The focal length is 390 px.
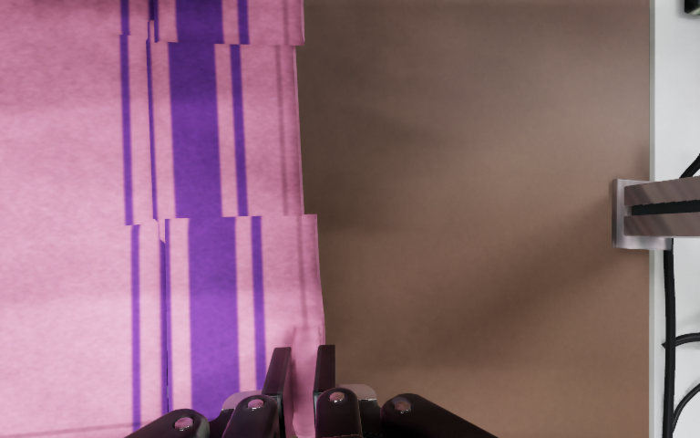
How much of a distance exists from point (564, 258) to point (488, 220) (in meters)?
0.071

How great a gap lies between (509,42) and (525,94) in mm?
43

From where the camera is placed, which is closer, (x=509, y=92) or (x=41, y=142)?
(x=41, y=142)

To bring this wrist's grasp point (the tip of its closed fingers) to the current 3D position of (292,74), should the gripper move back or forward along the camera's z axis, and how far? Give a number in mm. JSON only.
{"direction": "forward", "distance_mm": 20}

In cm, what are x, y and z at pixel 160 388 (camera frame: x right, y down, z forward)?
(-8.0, 7.2, 16.4)

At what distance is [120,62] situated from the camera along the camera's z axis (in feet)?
0.548

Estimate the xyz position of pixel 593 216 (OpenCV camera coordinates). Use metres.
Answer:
(0.196, -0.002, 0.311)

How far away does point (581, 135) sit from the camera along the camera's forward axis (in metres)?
0.312

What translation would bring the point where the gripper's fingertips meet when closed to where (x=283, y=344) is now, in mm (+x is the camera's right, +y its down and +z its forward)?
(-10, -8, 7)

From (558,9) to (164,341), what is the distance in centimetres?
36.4

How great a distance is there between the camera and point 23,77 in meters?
0.160

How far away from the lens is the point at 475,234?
293mm

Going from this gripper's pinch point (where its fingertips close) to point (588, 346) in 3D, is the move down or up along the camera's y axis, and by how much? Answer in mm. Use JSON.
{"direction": "down", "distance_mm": 40}

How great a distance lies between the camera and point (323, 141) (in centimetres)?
27.5

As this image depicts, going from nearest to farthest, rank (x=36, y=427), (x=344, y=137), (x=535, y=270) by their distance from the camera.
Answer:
1. (x=36, y=427)
2. (x=344, y=137)
3. (x=535, y=270)

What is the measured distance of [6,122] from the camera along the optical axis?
0.519 feet

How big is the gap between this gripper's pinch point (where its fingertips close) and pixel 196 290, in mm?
57

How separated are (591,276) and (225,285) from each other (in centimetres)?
28.6

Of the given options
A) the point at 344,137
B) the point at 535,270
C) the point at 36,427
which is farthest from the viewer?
the point at 535,270

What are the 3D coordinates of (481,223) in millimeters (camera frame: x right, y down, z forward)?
(100, 3, 294)

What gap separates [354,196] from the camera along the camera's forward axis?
0.910 ft

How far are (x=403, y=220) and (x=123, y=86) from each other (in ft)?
0.619

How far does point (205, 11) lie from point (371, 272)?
18.6 cm

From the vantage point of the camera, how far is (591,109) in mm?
315

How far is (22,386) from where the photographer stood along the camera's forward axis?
0.155 metres

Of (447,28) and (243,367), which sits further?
(447,28)

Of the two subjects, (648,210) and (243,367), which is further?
(648,210)
